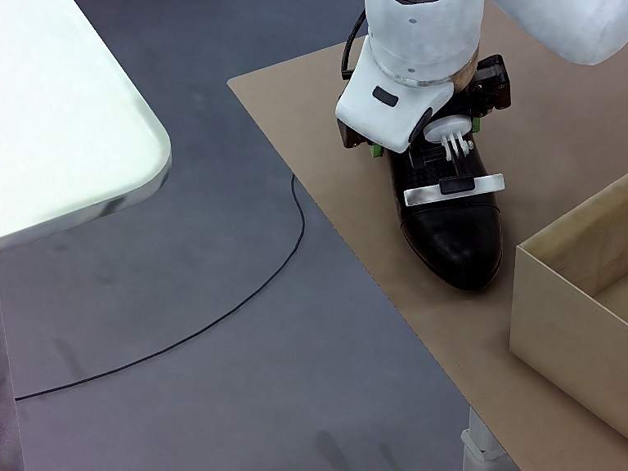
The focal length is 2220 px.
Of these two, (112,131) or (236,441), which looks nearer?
(112,131)

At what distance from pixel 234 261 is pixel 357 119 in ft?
4.75

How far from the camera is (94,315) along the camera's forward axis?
3.10 m

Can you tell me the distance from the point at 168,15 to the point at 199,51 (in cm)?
10.9

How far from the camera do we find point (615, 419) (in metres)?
1.76

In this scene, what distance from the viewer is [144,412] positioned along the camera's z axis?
296.3 centimetres

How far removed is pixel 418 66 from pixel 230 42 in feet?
6.11

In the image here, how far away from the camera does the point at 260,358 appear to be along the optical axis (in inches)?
119.42

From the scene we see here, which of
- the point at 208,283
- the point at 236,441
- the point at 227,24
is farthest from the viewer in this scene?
the point at 227,24

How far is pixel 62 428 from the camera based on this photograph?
2944 millimetres

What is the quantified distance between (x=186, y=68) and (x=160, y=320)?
1.839 feet

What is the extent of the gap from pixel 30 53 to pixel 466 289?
50.0 centimetres

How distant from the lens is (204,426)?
115.87 inches

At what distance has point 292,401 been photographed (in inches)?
117.07

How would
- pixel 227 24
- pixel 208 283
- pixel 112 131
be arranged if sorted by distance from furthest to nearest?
1. pixel 227 24
2. pixel 208 283
3. pixel 112 131

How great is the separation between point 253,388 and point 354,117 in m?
1.29

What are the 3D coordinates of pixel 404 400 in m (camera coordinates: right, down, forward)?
(0.121, 0.221, 2.973)

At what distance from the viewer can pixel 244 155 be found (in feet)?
10.97

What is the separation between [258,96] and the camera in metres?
2.08

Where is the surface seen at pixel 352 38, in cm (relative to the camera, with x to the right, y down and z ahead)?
(3.2, -16.2, 181.8)

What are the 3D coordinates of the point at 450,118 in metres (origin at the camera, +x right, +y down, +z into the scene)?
(0.109, -0.093, 1.770)

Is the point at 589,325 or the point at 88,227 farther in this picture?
the point at 88,227

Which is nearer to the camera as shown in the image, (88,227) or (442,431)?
(442,431)
